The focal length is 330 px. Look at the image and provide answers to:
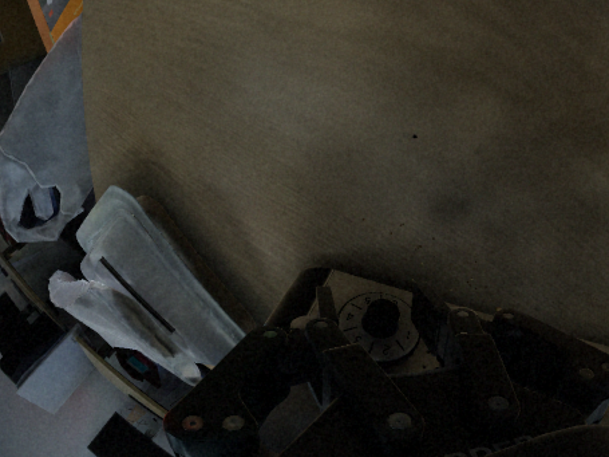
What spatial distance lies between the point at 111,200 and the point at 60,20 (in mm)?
421

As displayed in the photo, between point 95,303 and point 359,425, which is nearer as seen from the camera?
point 359,425

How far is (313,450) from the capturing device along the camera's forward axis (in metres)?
0.064

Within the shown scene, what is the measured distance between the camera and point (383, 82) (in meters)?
0.150

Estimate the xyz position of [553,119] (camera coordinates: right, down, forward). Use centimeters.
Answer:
(11.8, -5.0, 12.2)

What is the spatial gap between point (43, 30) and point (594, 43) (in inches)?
29.94

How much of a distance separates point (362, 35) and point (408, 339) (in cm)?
16.2

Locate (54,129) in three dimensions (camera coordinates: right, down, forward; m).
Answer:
(-0.364, -0.142, 0.376)

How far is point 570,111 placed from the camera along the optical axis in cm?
11.5

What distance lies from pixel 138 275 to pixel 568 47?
32.9 cm

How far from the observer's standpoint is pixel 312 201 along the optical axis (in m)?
0.216

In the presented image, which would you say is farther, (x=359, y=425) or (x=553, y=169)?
(x=553, y=169)

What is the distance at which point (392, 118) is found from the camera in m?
0.160

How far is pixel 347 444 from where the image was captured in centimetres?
6.5

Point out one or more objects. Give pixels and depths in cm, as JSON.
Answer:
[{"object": "white food container", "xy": [186, 308], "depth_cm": 28.7}, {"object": "white wrapping", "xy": [80, 302], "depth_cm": 23.8}, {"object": "white bag", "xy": [59, 144], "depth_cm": 39.1}, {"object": "white tray", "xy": [189, 259], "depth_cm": 30.2}]

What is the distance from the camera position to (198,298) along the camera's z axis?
290 millimetres

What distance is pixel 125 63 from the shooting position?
0.210 meters

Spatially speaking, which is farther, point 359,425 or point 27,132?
point 27,132
